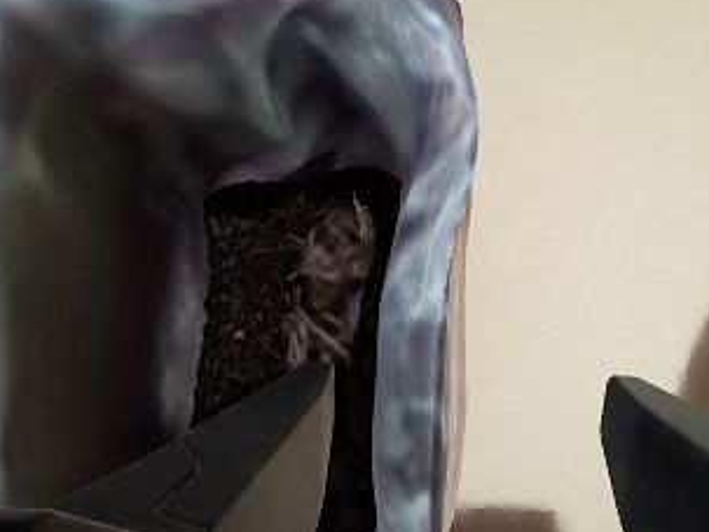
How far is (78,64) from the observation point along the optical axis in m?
0.157

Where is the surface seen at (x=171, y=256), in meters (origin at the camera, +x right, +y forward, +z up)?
(-0.058, 0.231, 0.003)

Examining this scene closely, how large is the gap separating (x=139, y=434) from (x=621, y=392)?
0.505ft

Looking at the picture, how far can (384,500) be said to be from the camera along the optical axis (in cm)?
12.0

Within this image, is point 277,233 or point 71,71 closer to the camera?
point 71,71

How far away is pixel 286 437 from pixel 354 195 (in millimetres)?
117

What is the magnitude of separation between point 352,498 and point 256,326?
6.9 centimetres

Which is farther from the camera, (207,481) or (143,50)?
(143,50)

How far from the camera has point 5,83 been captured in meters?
0.146

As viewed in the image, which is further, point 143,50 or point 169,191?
point 169,191

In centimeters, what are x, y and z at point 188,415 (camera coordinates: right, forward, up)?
(-5.7, 24.9, -5.2)

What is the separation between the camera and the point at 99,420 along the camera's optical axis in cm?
18.8

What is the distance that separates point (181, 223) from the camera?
0.236m

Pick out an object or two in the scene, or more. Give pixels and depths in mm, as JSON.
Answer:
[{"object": "open rectangular container", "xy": [17, 380], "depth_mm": 149}]

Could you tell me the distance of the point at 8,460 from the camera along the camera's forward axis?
144 millimetres

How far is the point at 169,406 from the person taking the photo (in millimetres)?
234

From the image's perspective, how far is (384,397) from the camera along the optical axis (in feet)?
0.401

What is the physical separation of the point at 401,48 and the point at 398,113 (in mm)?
14
